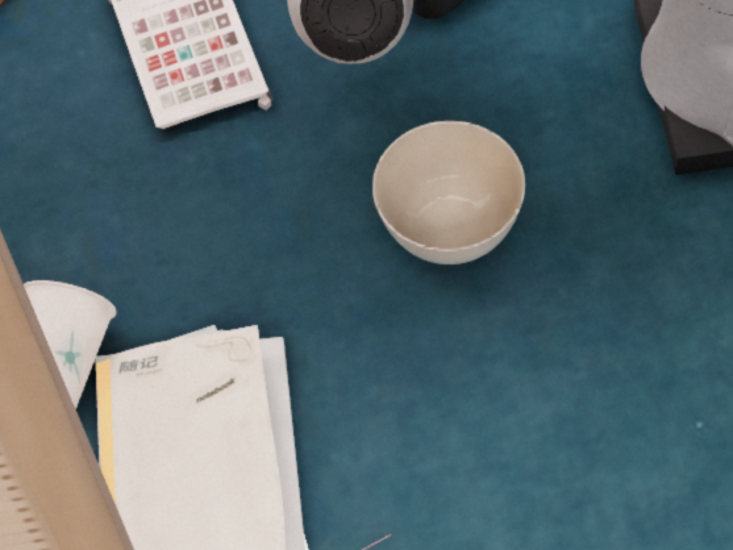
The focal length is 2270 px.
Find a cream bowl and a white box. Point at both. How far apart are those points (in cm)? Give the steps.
Cream bowl: pixel (461, 174), depth ≈ 180.6 cm
White box: pixel (178, 44), depth ≈ 188.1 cm
Difference across the image ≈ 25.7 cm
Depth difference = 188.1 − 180.6 = 7.5 cm
Distance = √(difference across the image² + depth difference²) = √(25.7² + 7.5²) = 26.8 cm
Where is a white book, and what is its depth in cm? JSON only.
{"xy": [173, 474], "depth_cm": 168.9}
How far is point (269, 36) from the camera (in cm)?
190.2
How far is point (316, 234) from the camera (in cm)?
180.2
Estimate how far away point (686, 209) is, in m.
1.799
